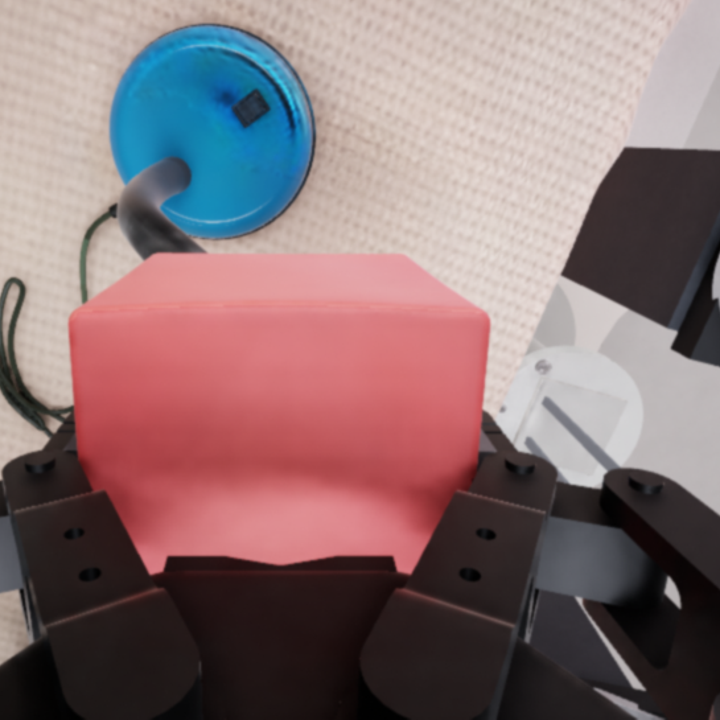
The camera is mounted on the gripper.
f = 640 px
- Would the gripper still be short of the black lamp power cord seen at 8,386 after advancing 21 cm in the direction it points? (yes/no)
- Yes
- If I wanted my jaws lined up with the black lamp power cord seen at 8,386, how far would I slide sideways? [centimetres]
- Left 21.1 cm
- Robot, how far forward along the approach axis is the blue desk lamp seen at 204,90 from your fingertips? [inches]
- 12.4 in
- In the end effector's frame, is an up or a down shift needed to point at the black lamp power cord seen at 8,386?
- Down
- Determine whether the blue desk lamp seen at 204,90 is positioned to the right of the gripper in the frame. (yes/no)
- No
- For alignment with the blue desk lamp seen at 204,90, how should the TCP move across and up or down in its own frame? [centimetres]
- Left 5.1 cm and up 9.4 cm
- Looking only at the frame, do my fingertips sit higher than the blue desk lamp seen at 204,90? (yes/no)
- No
